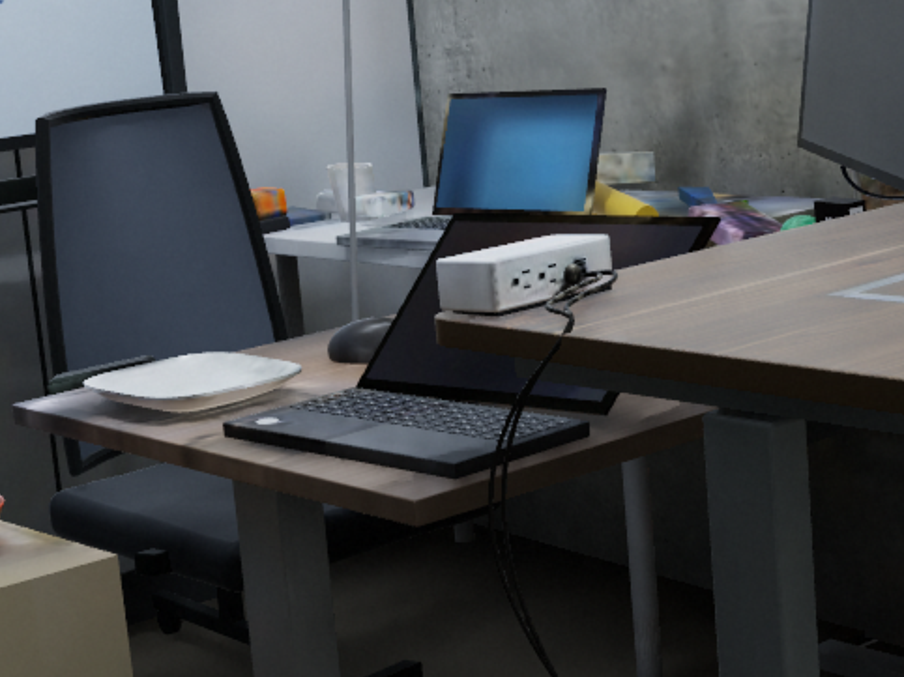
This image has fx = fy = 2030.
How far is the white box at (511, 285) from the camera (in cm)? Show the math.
True span: about 15.2 cm
Edge pixels: (437, 285), (612, 285)
Span in the image = 612 - 437 = 175 px
Distance from the camera = focal length * true span / span in the image = 2030 * 15.2 / 175 = 176.3 cm
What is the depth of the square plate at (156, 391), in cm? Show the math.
True span: about 23.0 cm
Edge pixels: (101, 395), (301, 367)
Span in the image = sqrt((301 - 101)^2 + (395 - 367)^2) = 202 px
Distance from the camera = focal length * true span / span in the image = 2030 * 23.0 / 202 = 231.1 cm
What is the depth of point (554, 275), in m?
1.723
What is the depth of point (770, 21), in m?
3.272
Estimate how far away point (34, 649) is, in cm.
205.0
